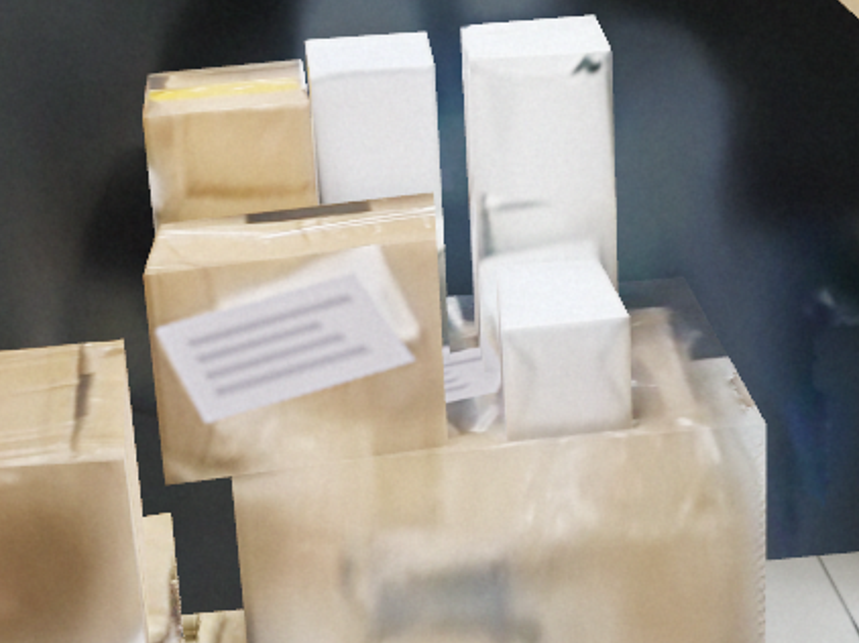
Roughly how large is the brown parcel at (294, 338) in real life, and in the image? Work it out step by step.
Actual size: about 18.2 cm
Opposite edges: (150, 356), (441, 321)
Apparent size = sqrt((441 - 150)^2 + (356 - 321)^2) = 293 px
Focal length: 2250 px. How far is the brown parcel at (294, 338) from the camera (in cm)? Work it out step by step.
Distance = focal length * actual size / apparent size = 2250 * 18.2 / 293 = 139.8 cm
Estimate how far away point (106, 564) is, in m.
1.421
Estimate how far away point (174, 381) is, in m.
1.393
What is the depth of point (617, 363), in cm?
143.8
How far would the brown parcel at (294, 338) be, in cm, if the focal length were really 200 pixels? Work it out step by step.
Distance = focal length * actual size / apparent size = 200 * 18.2 / 293 = 12.4 cm
